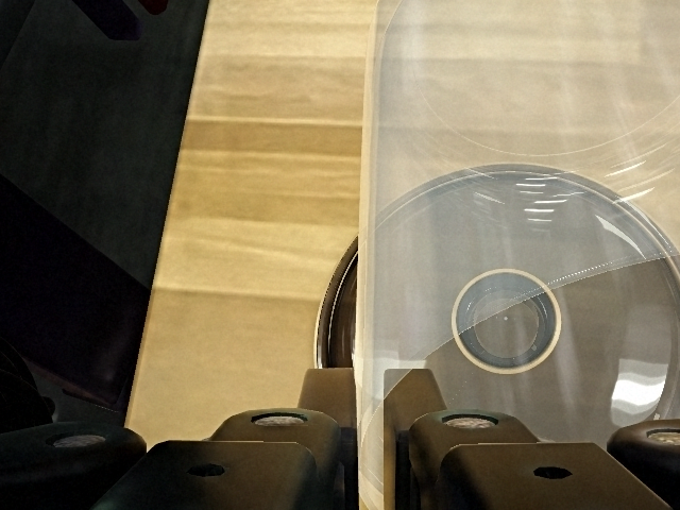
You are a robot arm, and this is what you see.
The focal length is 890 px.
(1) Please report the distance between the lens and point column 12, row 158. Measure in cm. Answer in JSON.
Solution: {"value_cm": 124}
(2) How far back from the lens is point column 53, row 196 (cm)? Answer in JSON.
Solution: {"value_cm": 121}
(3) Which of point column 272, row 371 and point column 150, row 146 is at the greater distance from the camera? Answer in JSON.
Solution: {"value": "point column 150, row 146"}
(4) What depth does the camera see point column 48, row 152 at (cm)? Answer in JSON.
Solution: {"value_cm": 123}
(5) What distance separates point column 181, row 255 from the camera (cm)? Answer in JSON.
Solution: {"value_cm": 32}
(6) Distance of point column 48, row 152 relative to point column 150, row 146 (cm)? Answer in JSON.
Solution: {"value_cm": 15}
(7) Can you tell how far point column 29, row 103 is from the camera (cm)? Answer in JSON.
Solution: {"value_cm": 126}
